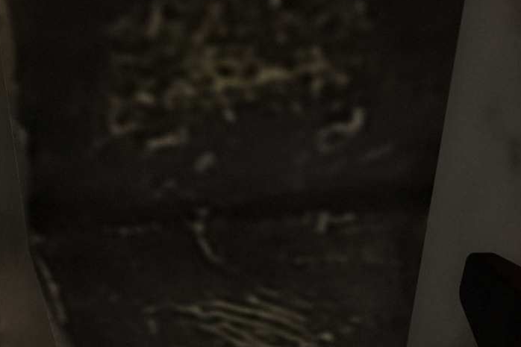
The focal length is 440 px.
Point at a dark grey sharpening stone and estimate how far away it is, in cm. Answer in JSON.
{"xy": [249, 324], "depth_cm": 8.3}
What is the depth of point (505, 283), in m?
0.07
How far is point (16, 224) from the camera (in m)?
0.09
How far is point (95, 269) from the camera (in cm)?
7.9
